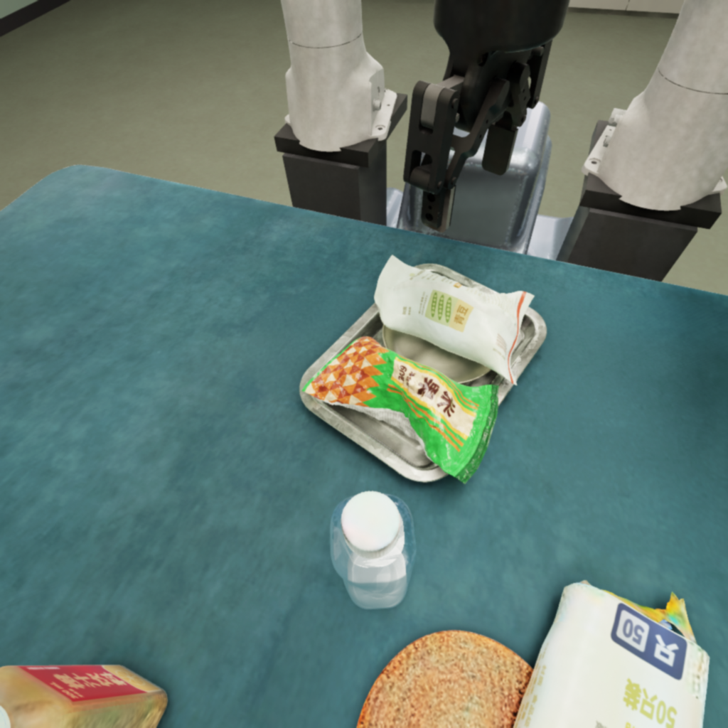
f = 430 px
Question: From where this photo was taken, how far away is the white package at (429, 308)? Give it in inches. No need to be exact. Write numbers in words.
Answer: eighteen inches

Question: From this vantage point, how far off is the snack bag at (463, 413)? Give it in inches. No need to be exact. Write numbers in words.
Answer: fifteen inches

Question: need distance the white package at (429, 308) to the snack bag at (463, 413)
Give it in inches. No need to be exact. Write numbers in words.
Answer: five inches

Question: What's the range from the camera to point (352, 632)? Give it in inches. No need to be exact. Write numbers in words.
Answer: fourteen inches

